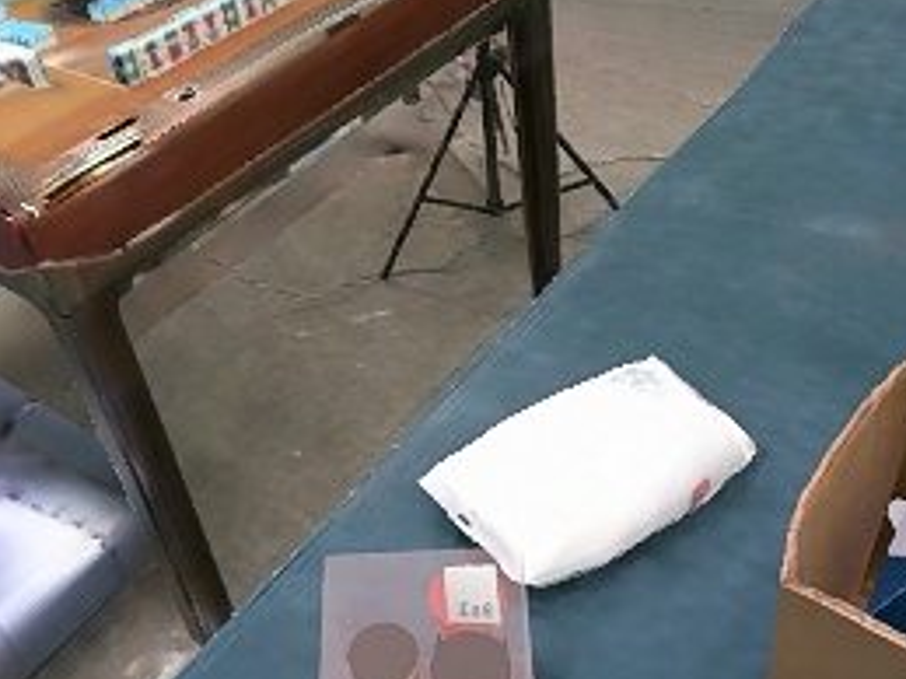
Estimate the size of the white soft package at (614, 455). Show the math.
Actual size ≈ 15.5 cm
Endpoints: (476, 539), (706, 401)
Apparent size = √((706 − 476)² + (539 − 401)²) = 268 px
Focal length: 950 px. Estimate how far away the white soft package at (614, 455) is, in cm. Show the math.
Depth = focal length × actual size ÷ apparent size = 950 × 15.5 ÷ 268 = 54.9 cm
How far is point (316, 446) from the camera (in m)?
1.660
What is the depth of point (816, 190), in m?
0.731
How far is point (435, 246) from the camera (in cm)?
208.6
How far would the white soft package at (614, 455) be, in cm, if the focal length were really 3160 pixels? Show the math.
Depth = focal length × actual size ÷ apparent size = 3160 × 15.5 ÷ 268 = 182.8 cm
